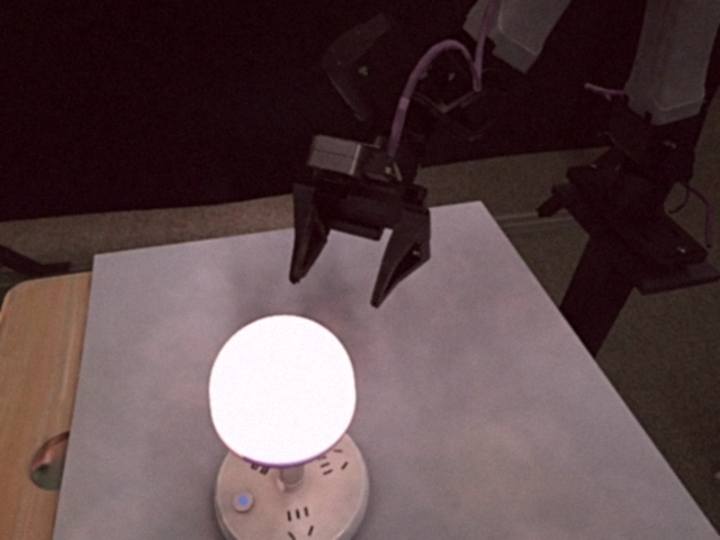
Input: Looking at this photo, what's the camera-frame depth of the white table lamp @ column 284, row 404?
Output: Roughly 27.7 centimetres.
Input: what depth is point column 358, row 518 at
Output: Roughly 39.3 centimetres.
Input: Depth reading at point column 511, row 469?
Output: Roughly 44.8 centimetres.
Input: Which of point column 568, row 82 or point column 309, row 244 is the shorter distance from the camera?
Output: Point column 309, row 244.
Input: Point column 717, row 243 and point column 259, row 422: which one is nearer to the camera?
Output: Point column 259, row 422.
